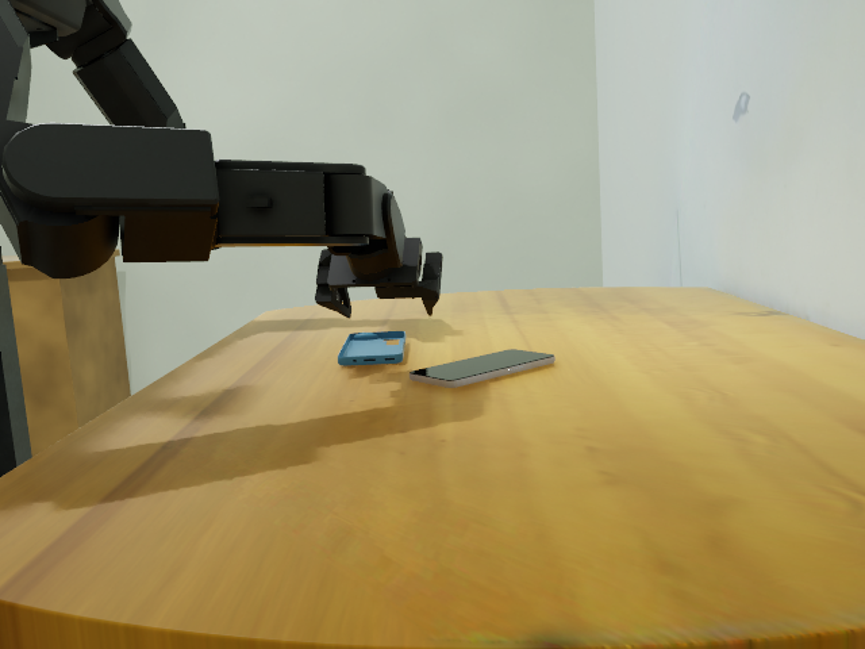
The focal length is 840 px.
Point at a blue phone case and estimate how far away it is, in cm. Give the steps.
Position in the image: (357, 345)
Edge pixels: (340, 349), (405, 346)
Size in the image = sqrt((405 - 340)^2 + (349 - 346)^2) = 65 px
Actual size ≈ 8.6 cm
Distance from the camera = focal length * actual size / size in the image = 840 * 8.6 / 65 = 111.1 cm
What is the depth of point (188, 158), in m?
0.724
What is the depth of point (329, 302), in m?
0.969
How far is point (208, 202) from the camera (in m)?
0.713
